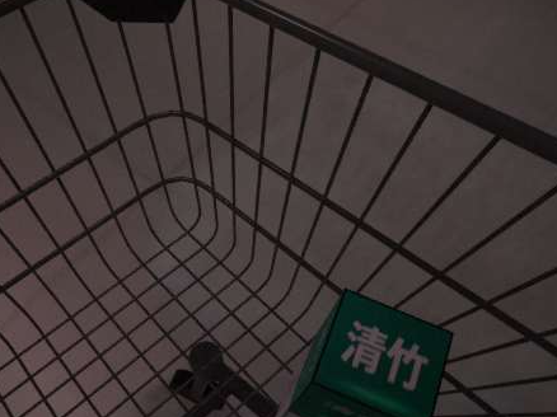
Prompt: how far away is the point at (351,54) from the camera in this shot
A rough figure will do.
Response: ~23 centimetres

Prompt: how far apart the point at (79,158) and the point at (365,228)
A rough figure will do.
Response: ~20 centimetres

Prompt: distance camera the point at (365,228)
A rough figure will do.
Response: ~32 centimetres

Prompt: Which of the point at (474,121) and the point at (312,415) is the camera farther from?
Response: the point at (312,415)

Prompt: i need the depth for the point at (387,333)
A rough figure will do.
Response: ~25 centimetres

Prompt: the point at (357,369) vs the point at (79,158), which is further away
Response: the point at (79,158)

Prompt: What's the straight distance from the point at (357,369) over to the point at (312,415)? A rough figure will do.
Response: ~7 centimetres

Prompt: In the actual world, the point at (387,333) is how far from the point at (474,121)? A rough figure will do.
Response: ~10 centimetres

